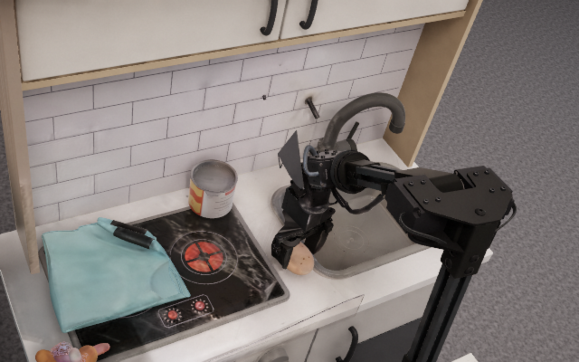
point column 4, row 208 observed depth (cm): 176.5
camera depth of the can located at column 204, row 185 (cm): 98.8
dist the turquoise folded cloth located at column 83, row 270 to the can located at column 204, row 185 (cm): 20.0
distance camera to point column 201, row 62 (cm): 89.0
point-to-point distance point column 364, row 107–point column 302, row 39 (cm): 21.1
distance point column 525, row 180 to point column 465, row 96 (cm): 41.3
